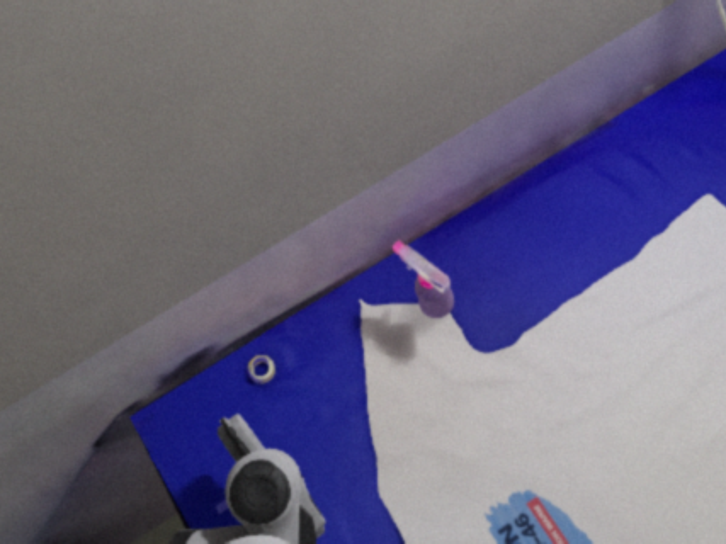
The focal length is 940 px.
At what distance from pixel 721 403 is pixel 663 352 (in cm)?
10.7

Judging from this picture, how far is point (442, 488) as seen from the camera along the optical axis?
1361 mm

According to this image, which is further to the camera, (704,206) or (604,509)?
(704,206)

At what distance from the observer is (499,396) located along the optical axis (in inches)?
55.13

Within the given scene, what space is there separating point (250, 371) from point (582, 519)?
532 mm

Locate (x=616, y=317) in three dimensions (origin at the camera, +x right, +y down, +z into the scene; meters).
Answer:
(0.383, 0.068, 1.425)

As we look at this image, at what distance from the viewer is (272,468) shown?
1.07 metres

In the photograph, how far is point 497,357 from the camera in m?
1.42

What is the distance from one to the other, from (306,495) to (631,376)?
521mm

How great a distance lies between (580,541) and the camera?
1.32 m

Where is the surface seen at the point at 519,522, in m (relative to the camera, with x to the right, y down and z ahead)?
(0.221, 0.355, 1.332)

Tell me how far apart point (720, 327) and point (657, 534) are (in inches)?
12.70

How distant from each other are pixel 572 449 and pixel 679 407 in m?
0.17

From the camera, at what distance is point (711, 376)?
1.38m

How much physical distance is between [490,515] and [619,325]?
34.5cm

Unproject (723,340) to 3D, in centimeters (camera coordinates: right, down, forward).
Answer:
(53.4, 10.2, 139.4)

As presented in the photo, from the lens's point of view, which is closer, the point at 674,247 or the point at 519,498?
the point at 519,498

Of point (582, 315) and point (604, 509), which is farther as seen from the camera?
point (582, 315)

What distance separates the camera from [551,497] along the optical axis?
4.397ft

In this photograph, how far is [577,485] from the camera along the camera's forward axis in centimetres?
134.1

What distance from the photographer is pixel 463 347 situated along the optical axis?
4.700ft
